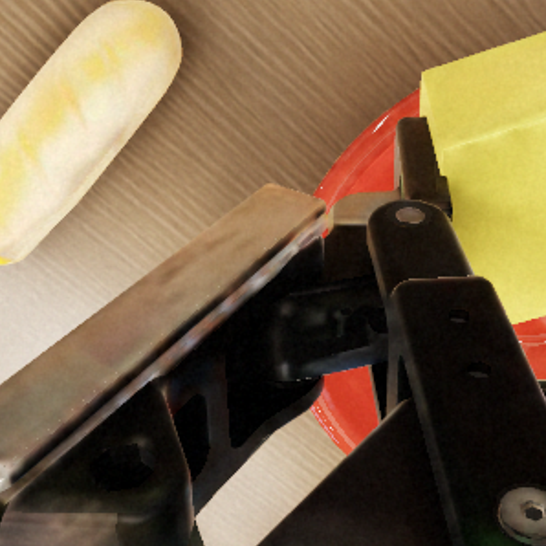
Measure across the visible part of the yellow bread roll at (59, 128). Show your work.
True size ≈ 3.1 cm
Endpoints: (18, 95), (106, 166)
Size in the image = √((106 - 18)² + (166 - 95)²) = 113 px
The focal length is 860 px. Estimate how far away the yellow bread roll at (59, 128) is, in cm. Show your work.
Depth = focal length · true size / size in the image = 860 · 3.1 / 113 = 23.6 cm
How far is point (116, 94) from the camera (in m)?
0.237
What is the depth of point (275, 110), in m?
0.263
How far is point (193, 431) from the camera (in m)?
0.106
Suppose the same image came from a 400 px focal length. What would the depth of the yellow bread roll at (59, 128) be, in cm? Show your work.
Depth = focal length · true size / size in the image = 400 · 3.1 / 113 = 11.0 cm
